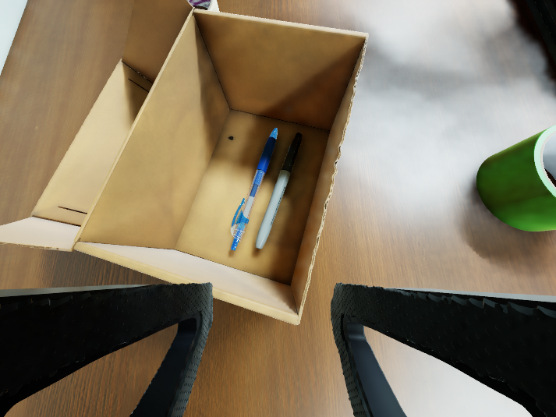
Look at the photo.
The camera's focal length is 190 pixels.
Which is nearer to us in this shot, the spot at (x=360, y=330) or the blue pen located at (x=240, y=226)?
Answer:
spot at (x=360, y=330)
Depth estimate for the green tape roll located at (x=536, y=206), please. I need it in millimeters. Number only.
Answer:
170
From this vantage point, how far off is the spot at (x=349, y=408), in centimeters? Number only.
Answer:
16.6
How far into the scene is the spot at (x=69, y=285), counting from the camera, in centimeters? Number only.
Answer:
19.7
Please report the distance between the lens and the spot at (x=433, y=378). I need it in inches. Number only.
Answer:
6.7
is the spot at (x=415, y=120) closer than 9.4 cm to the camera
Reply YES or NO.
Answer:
NO
